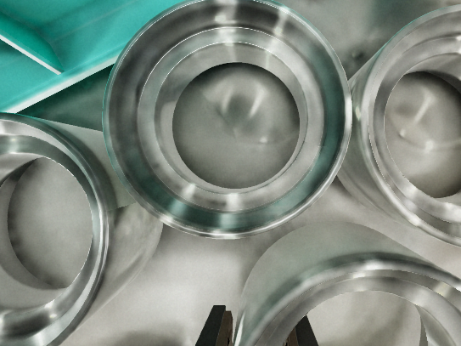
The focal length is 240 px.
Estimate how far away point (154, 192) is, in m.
0.074
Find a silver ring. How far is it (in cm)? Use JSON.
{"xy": [171, 65], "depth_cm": 8.2}
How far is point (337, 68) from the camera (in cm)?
7.2
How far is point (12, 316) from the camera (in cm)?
7.5
